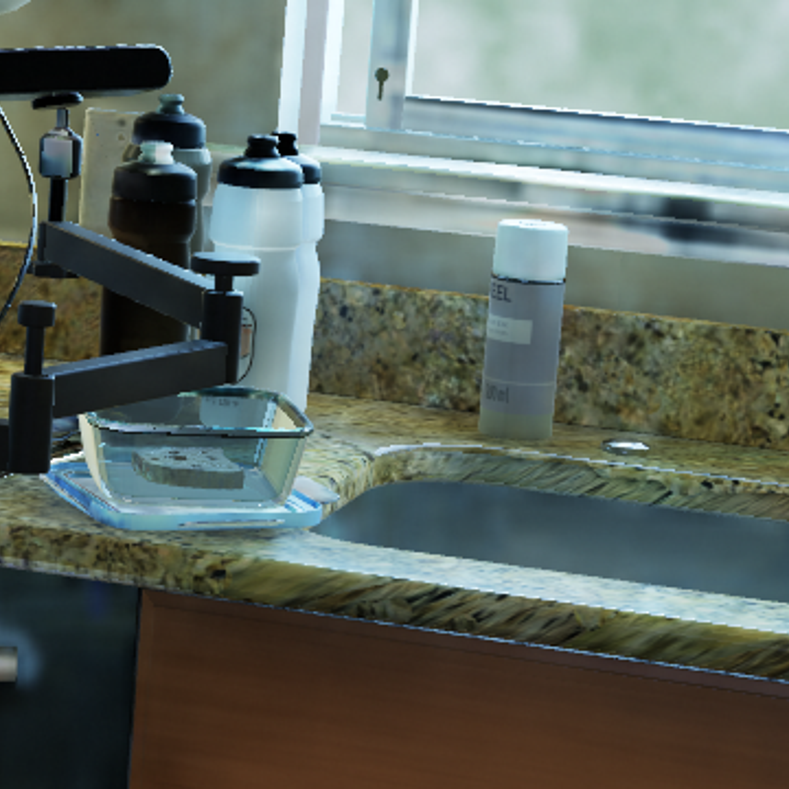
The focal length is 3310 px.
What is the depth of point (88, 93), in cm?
215.1
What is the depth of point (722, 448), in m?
2.73
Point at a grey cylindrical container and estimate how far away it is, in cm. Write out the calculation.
Pixel: (522, 364)
Edges: (514, 440), (533, 221)
Apparent size = √((533 - 514)² + (440 - 221)²) = 220 px
Real size ≈ 18.0 cm
Depth = focal length × real size / apparent size = 3310 × 18.0 / 220 = 270.8 cm
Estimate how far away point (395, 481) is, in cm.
265.0
